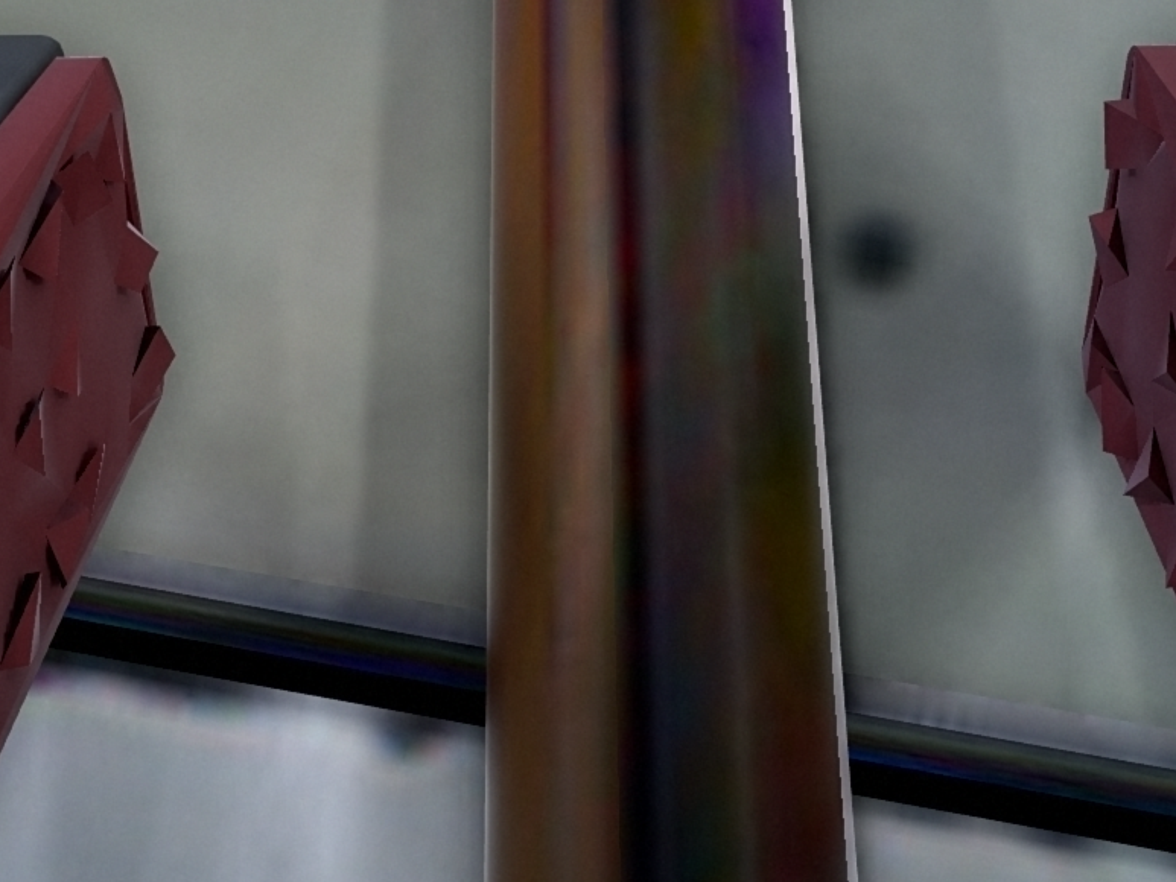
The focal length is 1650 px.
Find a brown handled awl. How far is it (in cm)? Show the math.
Location: (635, 76)
Endpoints: (490, 370), (818, 370)
Size in the image = 818 - 490 = 328 px
Actual size ~ 1.5 cm
Depth = focal length * actual size / size in the image = 1650 * 1.5 / 328 = 7.5 cm
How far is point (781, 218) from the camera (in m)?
0.074
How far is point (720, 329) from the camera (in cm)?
6.9
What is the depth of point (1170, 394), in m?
0.062
